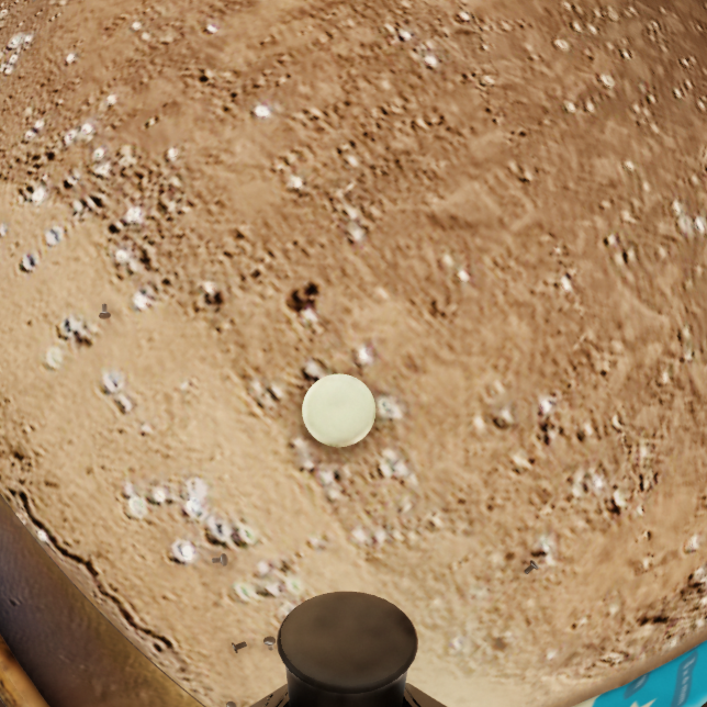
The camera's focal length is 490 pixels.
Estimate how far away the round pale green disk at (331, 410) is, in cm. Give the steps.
Physical size ~ 3.5 cm
Edge pixels: (302, 410), (375, 410)
Size in the image = 375 - 302 = 73 px
Distance = focal length * physical size / size in the image = 490 * 3.5 / 73 = 23.5 cm
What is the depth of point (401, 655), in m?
0.073
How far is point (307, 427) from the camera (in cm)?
22.9
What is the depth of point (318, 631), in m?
0.078
